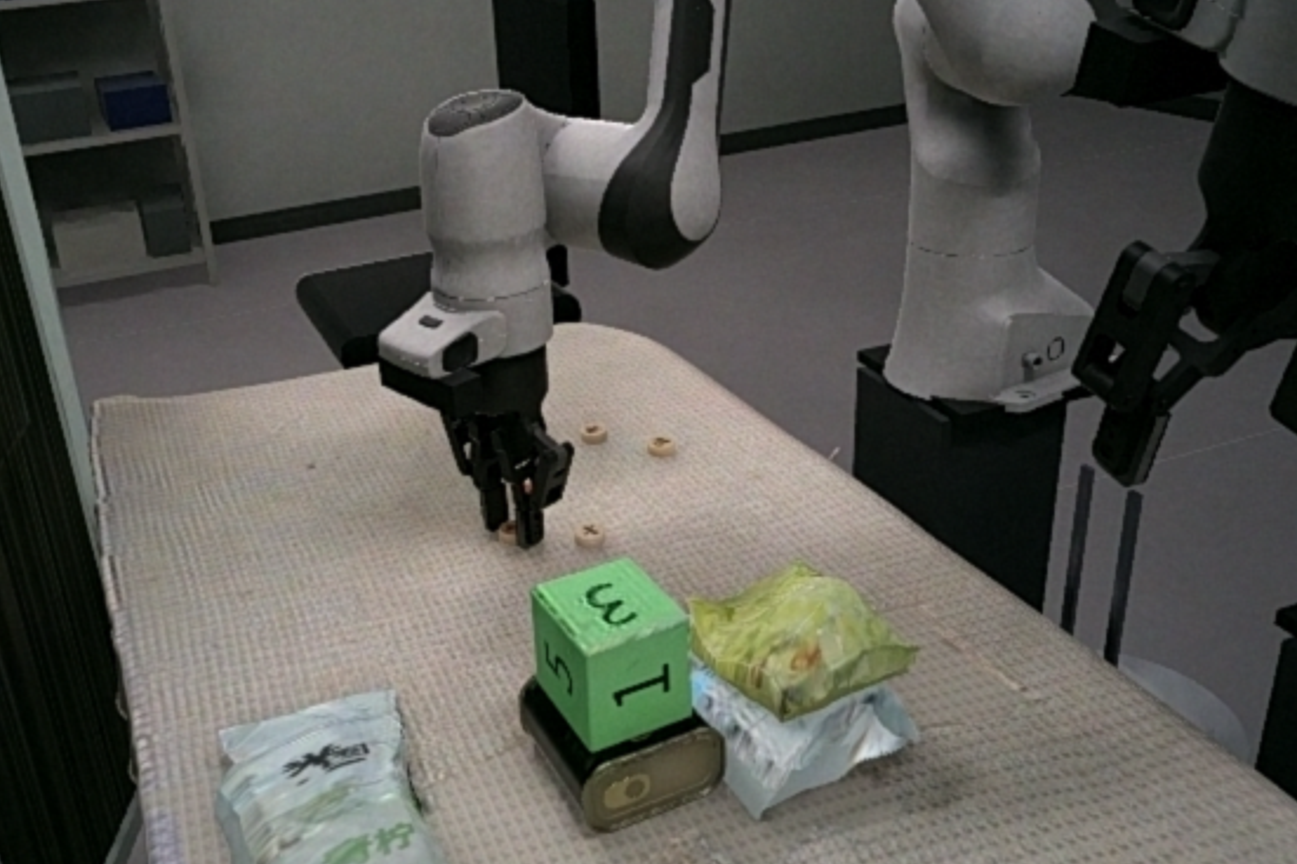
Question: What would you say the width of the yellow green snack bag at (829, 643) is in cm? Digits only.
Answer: 10.4

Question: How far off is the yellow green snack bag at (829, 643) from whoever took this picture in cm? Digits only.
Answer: 69.8

